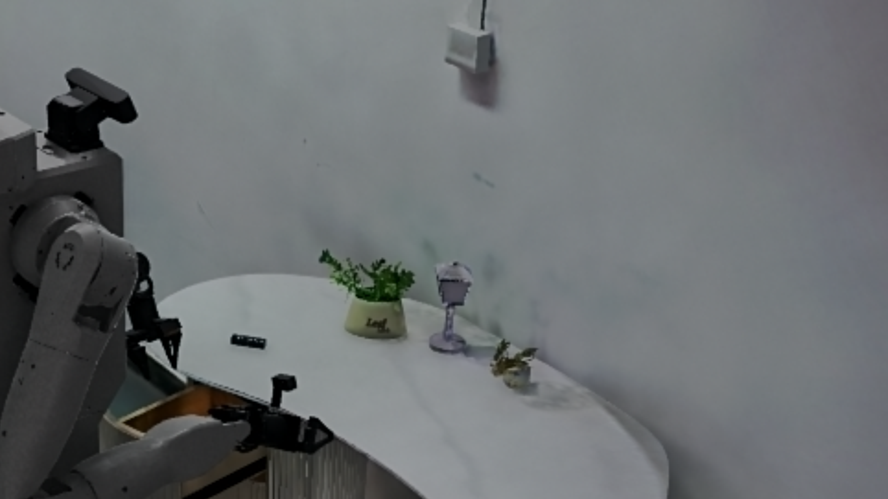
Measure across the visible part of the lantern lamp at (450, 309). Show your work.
Physical size ≈ 19.8 cm
Endpoints: (447, 355), (455, 261)
Apparent size = sqrt((455 - 447)^2 + (355 - 261)^2) = 94 px
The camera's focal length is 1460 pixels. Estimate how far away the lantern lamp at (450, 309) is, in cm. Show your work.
Depth = focal length * physical size / apparent size = 1460 * 19.8 / 94 = 307.5 cm
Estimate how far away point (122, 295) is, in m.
2.28
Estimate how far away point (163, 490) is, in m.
2.89
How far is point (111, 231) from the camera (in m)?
2.44
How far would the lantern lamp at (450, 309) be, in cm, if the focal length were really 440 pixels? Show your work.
Depth = focal length * physical size / apparent size = 440 * 19.8 / 94 = 92.7 cm
